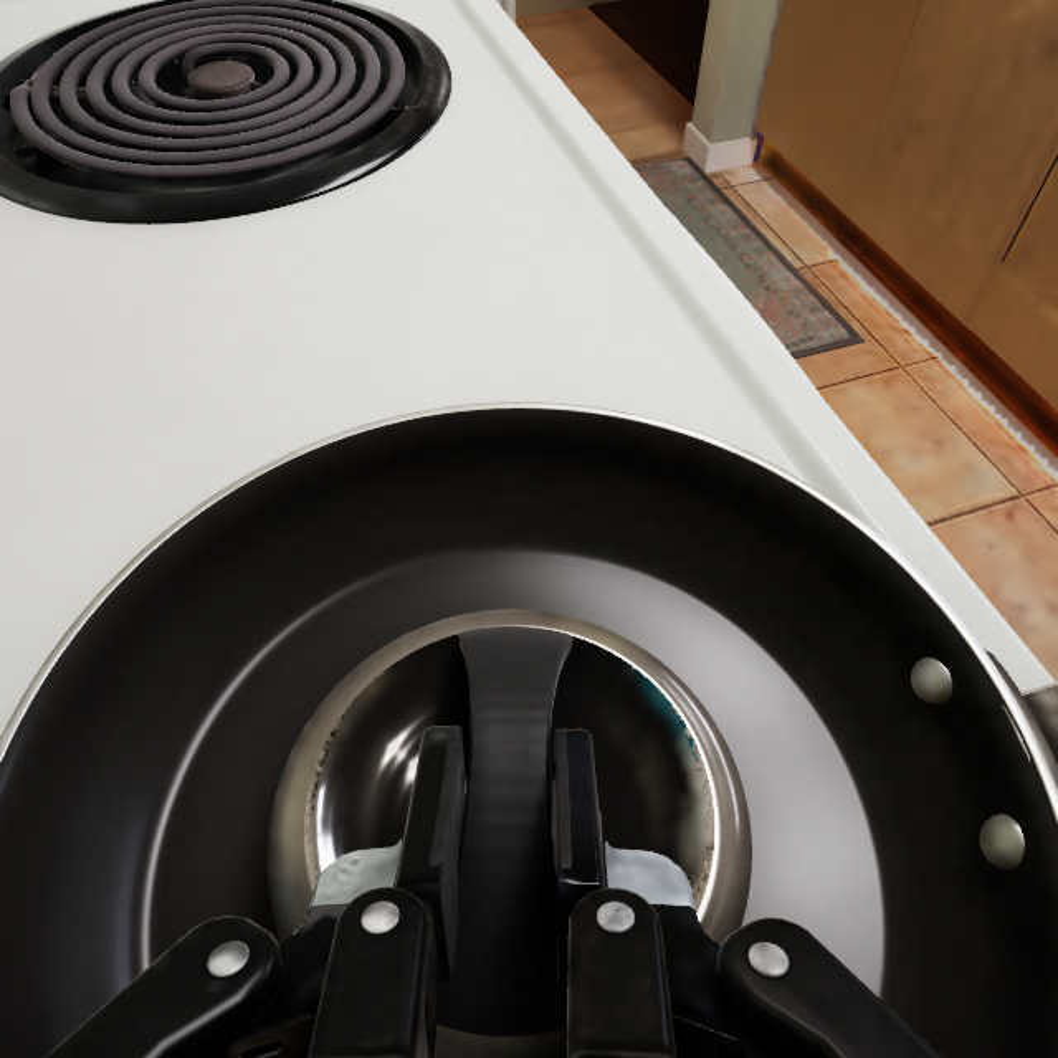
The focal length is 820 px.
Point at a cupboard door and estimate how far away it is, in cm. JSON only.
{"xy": [853, 48], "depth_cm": 164.3}
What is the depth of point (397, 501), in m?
0.224
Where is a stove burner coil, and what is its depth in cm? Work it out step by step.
Pixel: (219, 111)
Endpoints: (14, 121), (403, 58)
Apparent span = sqrt((403 - 14)**2 + (121 - 58)**2) = 394 px
Actual span ~ 18.9 cm
Depth = focal length * actual span / apparent span = 820 * 18.9 / 394 = 39.3 cm
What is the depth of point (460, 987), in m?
0.134
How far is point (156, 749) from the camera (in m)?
0.191
